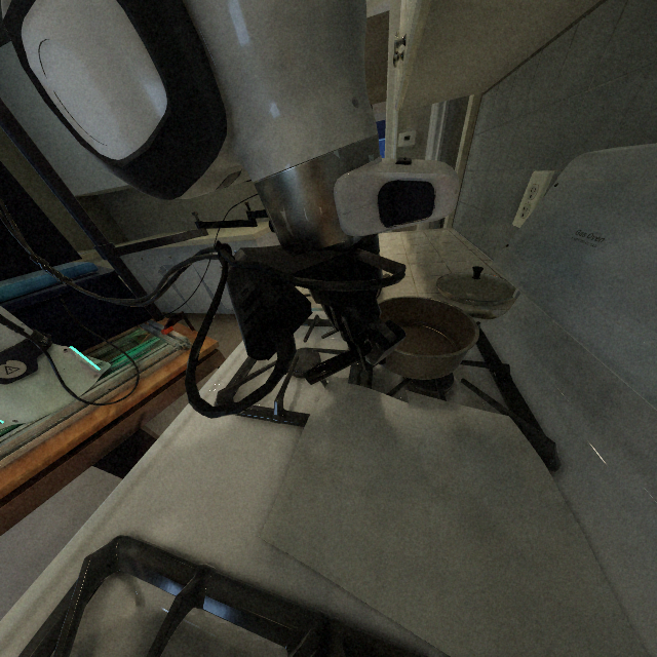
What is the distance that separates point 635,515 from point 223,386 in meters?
0.52

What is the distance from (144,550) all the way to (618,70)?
88.6 centimetres

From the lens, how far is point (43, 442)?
393 millimetres

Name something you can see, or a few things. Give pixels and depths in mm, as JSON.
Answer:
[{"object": "cabinet door", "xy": [414, 32], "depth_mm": 343}, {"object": "stove grate", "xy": [500, 376], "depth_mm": 309}, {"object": "glass pot lid", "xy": [465, 287], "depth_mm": 462}, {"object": "burner grate", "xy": [312, 625], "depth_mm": 149}, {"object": "white sheet", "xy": [386, 487], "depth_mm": 215}]

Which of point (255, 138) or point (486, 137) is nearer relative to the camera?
point (255, 138)

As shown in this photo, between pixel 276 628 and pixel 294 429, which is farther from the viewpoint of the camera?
pixel 294 429

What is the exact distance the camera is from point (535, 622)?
146 millimetres

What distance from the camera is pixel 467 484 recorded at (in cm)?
20.6

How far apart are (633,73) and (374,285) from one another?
0.58 metres

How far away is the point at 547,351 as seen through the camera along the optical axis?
1.030 feet

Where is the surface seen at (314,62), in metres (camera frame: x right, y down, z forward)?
(-0.006, -0.116, 0.085)

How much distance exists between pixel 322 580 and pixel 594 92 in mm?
793

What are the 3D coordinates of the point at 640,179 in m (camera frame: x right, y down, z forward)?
(0.307, -0.147, 0.193)

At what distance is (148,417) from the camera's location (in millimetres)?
497

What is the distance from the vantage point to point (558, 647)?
138 millimetres

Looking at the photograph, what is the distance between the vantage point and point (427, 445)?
231 millimetres

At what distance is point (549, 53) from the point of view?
1.411 feet

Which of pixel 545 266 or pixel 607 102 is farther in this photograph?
pixel 607 102
